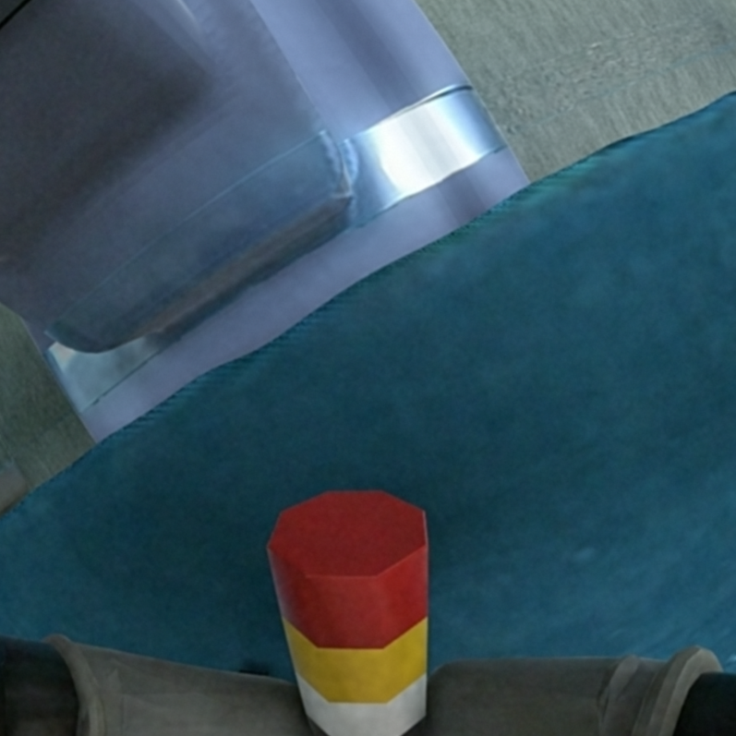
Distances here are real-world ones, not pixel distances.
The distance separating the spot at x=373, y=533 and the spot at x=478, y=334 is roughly 0.070 m.
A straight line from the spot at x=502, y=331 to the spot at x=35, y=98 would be 0.200 m long.
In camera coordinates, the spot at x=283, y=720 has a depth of 0.050 m.
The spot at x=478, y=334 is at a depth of 0.107 m.
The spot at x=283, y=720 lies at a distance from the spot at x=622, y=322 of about 0.109 m.
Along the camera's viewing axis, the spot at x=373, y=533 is 0.046 m out.
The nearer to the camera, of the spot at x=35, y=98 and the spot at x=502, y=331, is the spot at x=502, y=331.
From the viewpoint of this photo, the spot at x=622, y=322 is 0.106 m away.
